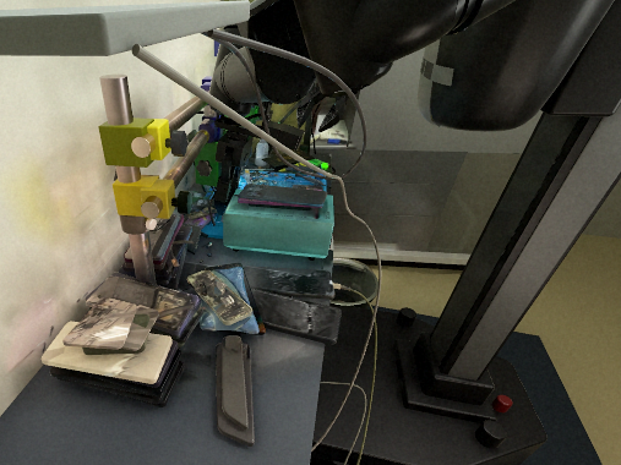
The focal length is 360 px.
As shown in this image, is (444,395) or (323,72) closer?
(323,72)

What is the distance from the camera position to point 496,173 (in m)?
1.980

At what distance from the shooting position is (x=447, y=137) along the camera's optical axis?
6.129ft

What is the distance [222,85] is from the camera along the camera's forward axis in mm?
593

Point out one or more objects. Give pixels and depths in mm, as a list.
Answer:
- black phone (259, 280): 665 mm
- dark grey bar (235, 384): 448 mm
- teal heating machine (295, 234): 725 mm

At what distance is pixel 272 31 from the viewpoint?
0.456m

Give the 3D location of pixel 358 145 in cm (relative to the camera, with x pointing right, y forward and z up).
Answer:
(16.2, 183.2, 36.8)

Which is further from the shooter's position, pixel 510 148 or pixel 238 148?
pixel 510 148

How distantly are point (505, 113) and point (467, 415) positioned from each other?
0.769m

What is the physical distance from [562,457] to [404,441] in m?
0.697

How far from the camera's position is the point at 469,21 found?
43.6 centimetres

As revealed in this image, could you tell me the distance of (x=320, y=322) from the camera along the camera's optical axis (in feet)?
1.946

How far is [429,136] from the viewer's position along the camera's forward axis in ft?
6.085

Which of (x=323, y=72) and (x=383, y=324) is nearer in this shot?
(x=323, y=72)

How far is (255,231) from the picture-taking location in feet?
2.371

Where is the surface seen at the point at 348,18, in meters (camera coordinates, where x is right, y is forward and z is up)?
(0.023, 0.406, 0.198)

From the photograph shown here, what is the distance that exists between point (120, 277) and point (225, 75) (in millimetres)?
353

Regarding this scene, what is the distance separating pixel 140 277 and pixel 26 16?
482 millimetres
